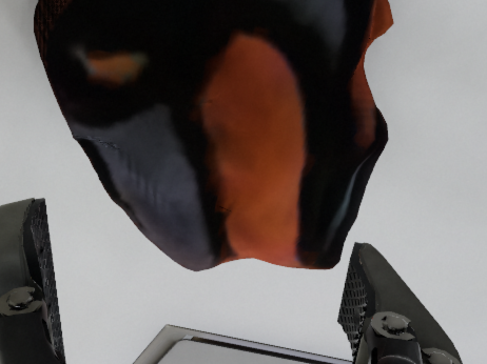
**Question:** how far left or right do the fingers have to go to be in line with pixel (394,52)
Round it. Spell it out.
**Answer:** Ten centimetres to the right

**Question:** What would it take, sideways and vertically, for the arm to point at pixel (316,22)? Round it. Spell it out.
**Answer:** Four centimetres to the right and seven centimetres up

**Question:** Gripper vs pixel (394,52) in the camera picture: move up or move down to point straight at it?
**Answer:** Up

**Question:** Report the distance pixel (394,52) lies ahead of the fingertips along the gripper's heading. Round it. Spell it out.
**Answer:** Ten centimetres

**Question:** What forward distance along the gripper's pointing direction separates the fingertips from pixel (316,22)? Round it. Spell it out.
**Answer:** Three centimetres

